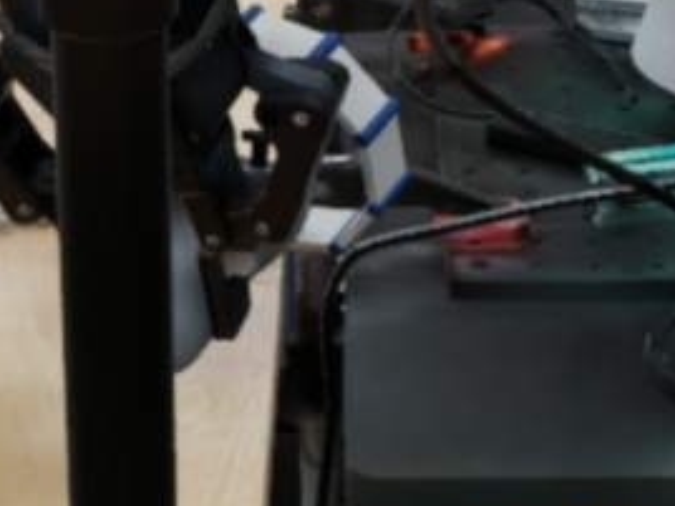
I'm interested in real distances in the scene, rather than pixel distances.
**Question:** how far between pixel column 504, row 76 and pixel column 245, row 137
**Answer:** 45.6 cm

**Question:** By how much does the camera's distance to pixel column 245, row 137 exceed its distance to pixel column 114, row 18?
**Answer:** 29.6 cm

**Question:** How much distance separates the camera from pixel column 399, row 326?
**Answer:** 120.8 cm

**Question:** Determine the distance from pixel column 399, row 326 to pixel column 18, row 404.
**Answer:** 16.2 cm

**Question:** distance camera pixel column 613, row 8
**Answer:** 146.4 cm

